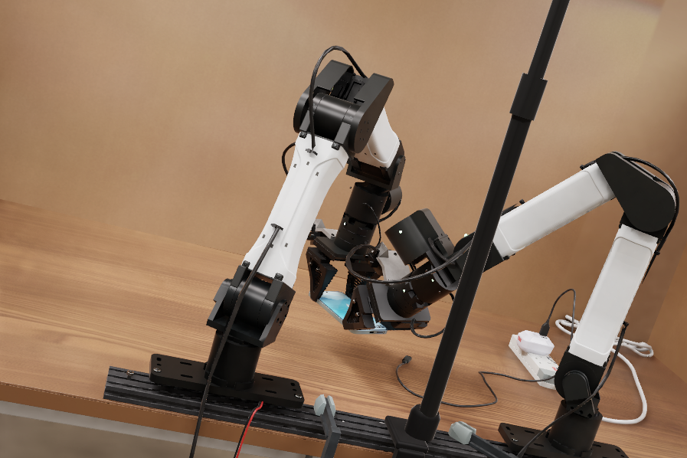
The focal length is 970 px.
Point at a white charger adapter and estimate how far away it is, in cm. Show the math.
Location: (528, 339)
Edges: (516, 338), (553, 347)
Size in the image = √((553 − 516)² + (347 − 338)²) = 38 px
True size ≈ 7.2 cm
Distance from the camera = focal length × true size ÷ size in the image = 970 × 7.2 ÷ 38 = 183.8 cm
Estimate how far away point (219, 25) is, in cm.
185.1
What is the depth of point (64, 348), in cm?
131.0
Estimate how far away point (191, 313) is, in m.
1.585
